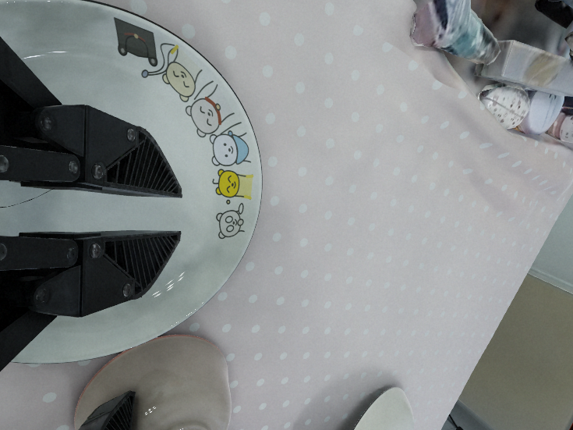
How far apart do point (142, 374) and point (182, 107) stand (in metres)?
0.197

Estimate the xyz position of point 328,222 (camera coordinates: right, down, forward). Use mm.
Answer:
(41, 7, 387)

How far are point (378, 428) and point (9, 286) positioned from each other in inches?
18.30

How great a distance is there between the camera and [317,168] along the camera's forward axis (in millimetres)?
358

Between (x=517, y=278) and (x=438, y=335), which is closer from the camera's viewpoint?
(x=438, y=335)

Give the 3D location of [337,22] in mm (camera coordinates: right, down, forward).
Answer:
(41, -150, 319)

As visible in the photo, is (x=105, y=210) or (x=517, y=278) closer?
(x=105, y=210)

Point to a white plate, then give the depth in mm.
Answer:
[393,426], 486 mm

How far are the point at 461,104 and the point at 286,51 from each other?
0.615 feet

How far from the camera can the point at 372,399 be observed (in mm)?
536

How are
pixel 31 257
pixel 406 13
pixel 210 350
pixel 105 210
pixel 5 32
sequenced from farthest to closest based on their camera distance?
pixel 210 350 > pixel 406 13 > pixel 105 210 > pixel 5 32 > pixel 31 257

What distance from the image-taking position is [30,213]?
0.248m

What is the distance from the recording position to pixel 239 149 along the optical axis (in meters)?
0.279

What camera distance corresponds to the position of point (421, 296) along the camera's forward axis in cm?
51.0

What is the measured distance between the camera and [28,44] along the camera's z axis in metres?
0.214

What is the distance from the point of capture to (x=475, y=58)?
0.359 meters

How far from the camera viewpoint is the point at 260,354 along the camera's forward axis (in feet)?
1.324

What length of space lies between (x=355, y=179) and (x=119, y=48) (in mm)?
224
